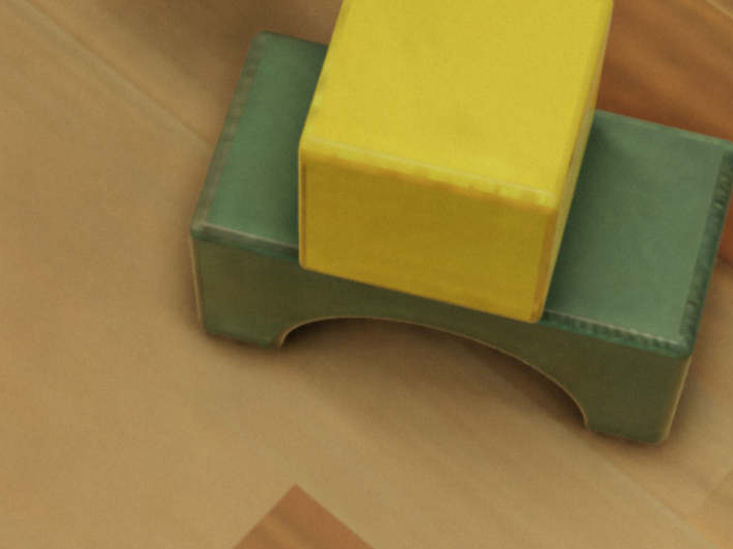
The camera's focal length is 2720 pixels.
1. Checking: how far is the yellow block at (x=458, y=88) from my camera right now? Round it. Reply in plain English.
The depth of the yellow block at (x=458, y=88) is 0.30 metres.
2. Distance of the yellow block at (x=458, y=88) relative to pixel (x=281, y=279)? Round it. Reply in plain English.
Going straight from pixel (x=281, y=279) to the yellow block at (x=458, y=88) covers 0.04 metres.
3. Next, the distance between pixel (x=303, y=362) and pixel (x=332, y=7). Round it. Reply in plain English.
distance from pixel (x=303, y=362) to pixel (x=332, y=7) is roughly 0.05 metres
